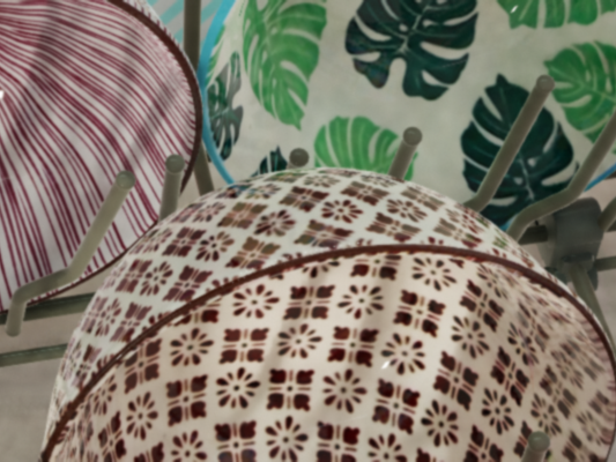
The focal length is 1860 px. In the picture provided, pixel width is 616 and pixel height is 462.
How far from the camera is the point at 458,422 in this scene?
0.404m

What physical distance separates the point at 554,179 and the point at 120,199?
12.8 centimetres

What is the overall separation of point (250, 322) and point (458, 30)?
0.377ft

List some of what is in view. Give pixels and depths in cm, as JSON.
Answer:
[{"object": "wire dish rack", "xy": [572, 217], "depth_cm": 46.7}]

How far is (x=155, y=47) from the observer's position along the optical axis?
0.411 metres

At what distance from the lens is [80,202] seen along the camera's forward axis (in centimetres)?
44.8

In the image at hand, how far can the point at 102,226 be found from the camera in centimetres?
39.7

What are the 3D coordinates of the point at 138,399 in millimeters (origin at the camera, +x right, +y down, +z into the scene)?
(-36, 36, 395)

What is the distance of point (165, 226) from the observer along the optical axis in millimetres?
352

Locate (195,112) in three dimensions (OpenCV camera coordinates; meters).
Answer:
(-0.025, -0.026, 0.409)

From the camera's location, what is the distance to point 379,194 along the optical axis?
34.2 centimetres

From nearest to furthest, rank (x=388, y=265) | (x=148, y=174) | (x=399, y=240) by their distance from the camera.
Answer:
1. (x=399, y=240)
2. (x=388, y=265)
3. (x=148, y=174)

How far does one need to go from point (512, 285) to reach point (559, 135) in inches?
3.98

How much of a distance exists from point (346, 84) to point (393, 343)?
8.8cm

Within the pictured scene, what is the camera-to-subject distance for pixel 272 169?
1.455 feet

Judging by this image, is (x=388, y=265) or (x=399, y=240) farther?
(x=388, y=265)

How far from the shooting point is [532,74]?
47.1cm

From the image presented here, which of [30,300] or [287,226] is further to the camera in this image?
[30,300]
